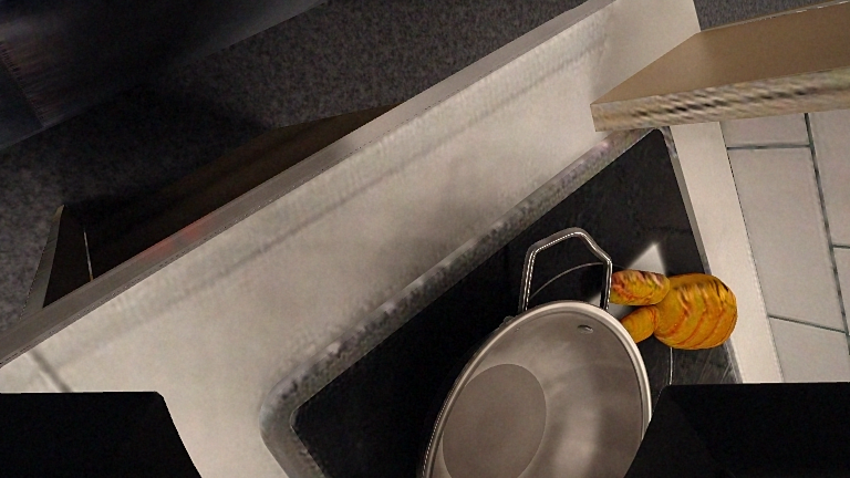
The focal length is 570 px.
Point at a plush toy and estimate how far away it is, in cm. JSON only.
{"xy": [712, 304], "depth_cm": 22.8}
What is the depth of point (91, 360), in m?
0.136
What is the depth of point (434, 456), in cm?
15.1
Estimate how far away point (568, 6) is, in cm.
105.0
